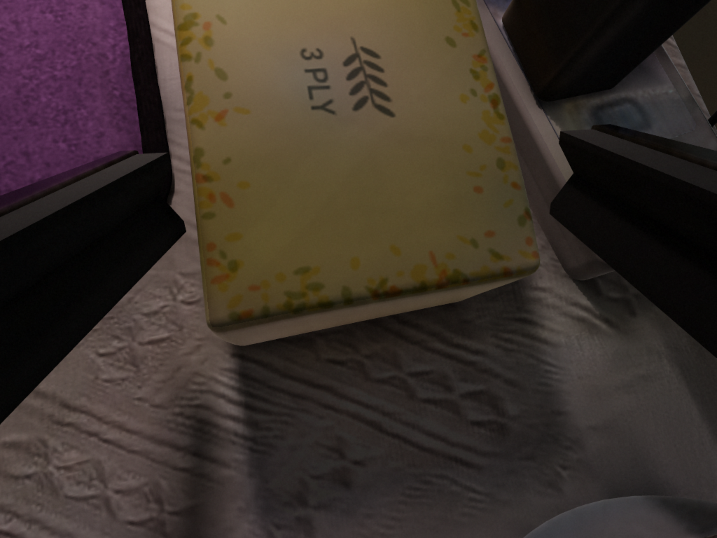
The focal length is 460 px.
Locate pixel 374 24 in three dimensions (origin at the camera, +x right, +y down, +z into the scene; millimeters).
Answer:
(5, -68, 126)

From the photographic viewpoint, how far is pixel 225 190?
0.108 m

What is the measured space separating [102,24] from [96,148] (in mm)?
48

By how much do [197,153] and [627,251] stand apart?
95 millimetres

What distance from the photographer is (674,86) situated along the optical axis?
0.172 metres

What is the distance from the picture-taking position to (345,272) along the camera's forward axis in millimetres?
109

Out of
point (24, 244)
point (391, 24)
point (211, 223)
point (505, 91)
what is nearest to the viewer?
point (24, 244)

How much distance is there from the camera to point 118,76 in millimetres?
160

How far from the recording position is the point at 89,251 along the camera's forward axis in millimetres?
82

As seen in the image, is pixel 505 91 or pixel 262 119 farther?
pixel 505 91

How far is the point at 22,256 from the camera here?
0.062 m

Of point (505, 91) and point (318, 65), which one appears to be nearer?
point (318, 65)

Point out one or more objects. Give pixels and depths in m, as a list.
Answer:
- yellow tissue pack [372, 221]: 0.112 m

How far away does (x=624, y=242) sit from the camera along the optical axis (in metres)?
0.083

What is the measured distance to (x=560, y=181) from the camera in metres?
0.156

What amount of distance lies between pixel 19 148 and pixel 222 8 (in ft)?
0.280

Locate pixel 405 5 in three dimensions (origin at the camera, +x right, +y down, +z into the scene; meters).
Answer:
(0.013, -0.075, 0.129)

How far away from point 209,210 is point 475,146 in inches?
2.76
